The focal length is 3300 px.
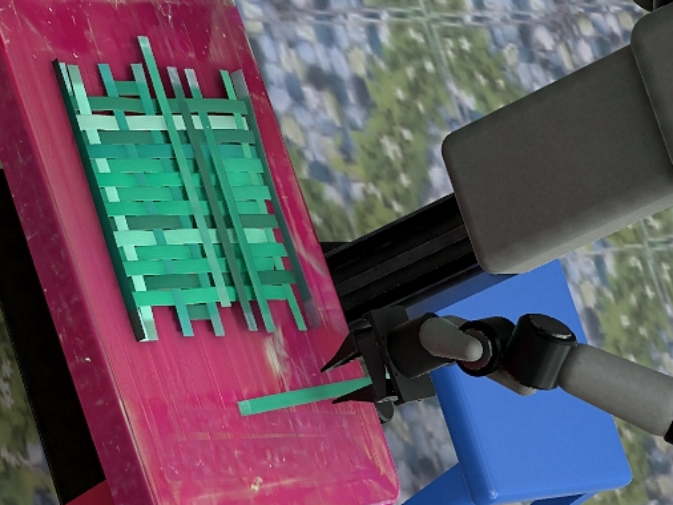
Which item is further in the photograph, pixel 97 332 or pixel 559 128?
pixel 559 128

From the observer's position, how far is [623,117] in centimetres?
353.8

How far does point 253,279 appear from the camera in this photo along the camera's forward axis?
11.283 feet

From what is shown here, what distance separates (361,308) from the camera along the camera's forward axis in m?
3.874

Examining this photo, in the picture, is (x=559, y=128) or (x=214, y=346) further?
(x=559, y=128)

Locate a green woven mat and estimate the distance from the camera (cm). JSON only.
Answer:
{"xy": [113, 138], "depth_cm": 334.8}

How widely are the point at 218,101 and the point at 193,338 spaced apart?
30.0cm

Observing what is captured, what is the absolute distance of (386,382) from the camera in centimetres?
339.8

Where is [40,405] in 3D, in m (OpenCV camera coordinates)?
(-0.340, 0.176, 3.785)

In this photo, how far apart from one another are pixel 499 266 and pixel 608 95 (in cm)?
23.5

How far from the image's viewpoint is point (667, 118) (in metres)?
3.474

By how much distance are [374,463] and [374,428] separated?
0.142ft

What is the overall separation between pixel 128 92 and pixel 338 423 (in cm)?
41.7

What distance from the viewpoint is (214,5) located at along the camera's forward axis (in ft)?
11.813

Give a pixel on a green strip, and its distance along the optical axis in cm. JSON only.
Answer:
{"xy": [306, 398], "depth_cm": 345.4}

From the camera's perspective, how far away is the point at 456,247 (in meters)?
3.815

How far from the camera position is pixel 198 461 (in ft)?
10.730

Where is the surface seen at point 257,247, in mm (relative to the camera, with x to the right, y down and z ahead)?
(-84, -5, 3481)

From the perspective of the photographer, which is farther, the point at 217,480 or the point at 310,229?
the point at 310,229
